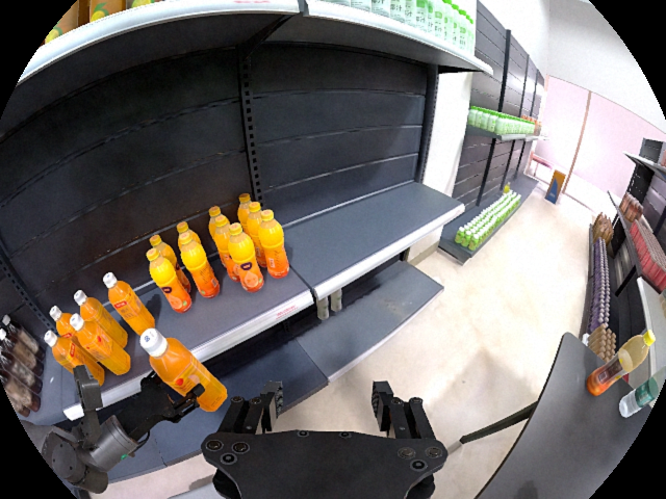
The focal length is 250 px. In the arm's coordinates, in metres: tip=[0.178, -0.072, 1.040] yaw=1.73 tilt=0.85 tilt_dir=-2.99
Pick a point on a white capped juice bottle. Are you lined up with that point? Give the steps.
White capped juice bottle: at (178, 359)
Where the gripper would land if lowered straight down: (331, 459)
Error right in the image ≈ -0.202 m
Error up in the image ≈ 0.064 m
Image right, in the arm's axes = (cos(yaw), sin(yaw)) = (cos(1.73), sin(1.73)) = (-0.159, 0.987)
Image up, in the arm's axes = (-sin(yaw), cos(yaw)) = (-0.987, -0.159)
Move = error right * image right + error up * image up = -0.202 * (-0.159, 0.987) + 0.064 * (-0.987, -0.159) = (-0.031, -0.210) m
Target = tip + move = (0.178, -0.072) + (-0.031, -0.210) = (0.147, -0.282) m
Length of the move = sqrt((-0.031)^2 + (-0.210)^2) = 0.212 m
Lined up (within 0.02 m)? 0.212 >= 0.02, so no
